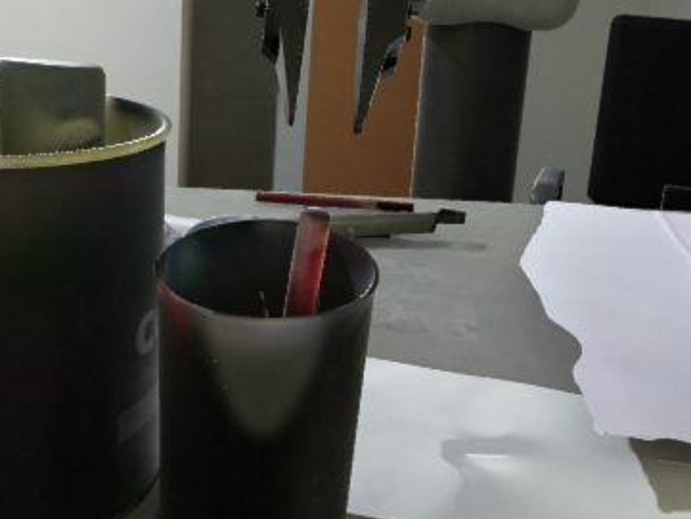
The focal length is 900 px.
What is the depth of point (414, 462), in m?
0.373
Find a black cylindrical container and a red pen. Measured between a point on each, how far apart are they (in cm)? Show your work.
Black cylindrical container: at (280, 397), depth ≈ 25.9 cm
Red pen: at (307, 242), depth ≈ 24.6 cm
Offset across the image ≈ 4.6 cm
Depth offset = 25.9 - 24.6 = 1.3 cm
Straight-line distance = √(offset across the image² + depth offset²) = √(4.6² + 1.3²) = 4.8 cm
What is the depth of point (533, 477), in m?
0.369
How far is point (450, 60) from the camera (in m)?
1.052
